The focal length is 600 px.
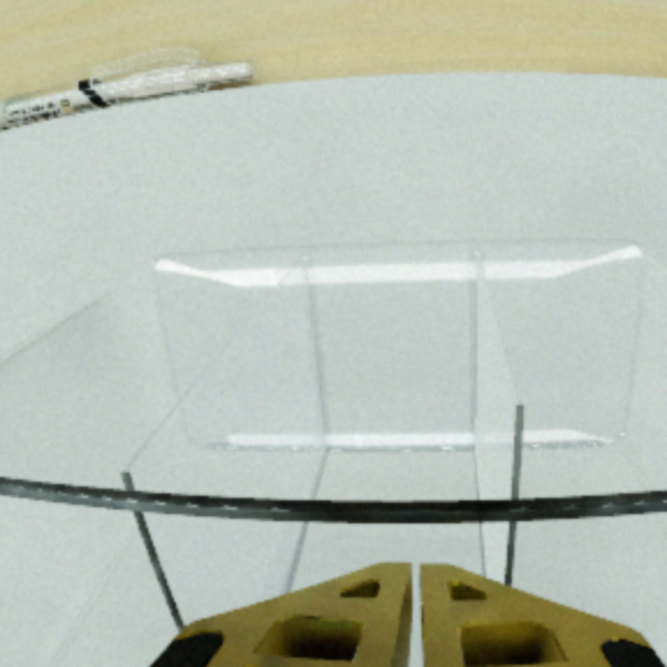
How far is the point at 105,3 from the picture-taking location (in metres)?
0.184

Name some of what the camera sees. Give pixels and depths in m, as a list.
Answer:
- white pen (144,86): 0.174 m

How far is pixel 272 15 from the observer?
17.4 cm

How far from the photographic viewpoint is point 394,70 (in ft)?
0.558

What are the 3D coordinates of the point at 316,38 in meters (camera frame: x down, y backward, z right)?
(-0.092, -0.173, -0.007)

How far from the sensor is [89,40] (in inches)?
7.33

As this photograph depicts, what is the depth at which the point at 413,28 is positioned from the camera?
0.549 ft

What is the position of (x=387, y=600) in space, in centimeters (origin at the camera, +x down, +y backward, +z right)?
(3.5, -7.3, 0.6)

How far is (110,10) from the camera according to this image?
0.603 feet

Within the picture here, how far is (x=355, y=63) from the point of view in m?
0.172

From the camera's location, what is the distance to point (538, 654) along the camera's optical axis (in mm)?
64
